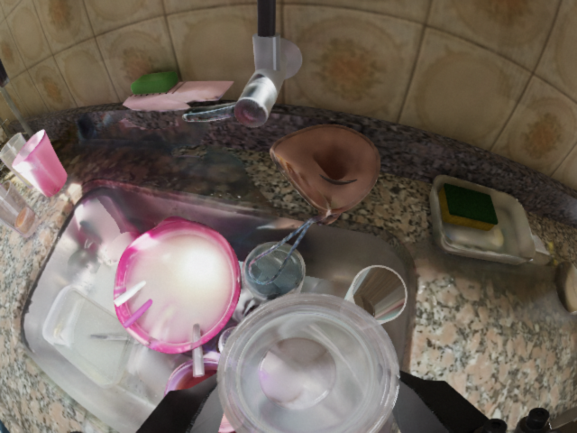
**Question:** Along the approach vector, what's the offset from the TCP to the sponge at 463,209? In inches, please. Number only.
**Answer:** 7

**Question:** With depth held fixed, what translation aligns the gripper with the sponge at 463,209? In inches, please.
**Answer:** right: 8; up: 4

**Question:** Project the fingertip-to-pink basin at 190,284 vector onto the approach axis: how long is it? In inches, please. Number only.
**Answer:** 9

**Question:** Is the clear plastic food container at 109,358 beyond where the jaws end up after a 5 inches advance along their pointing direction? Return a boolean.
**Answer:** true

**Question:** what depth is the sponge tray at 512,227 at
In inches, please. Number only.
**Answer:** 11

**Question:** which direction should the robot hand go, and how much, to face the sponge tray at 512,227 straight on
In inches, please.
**Answer:** right: 13; up: 3

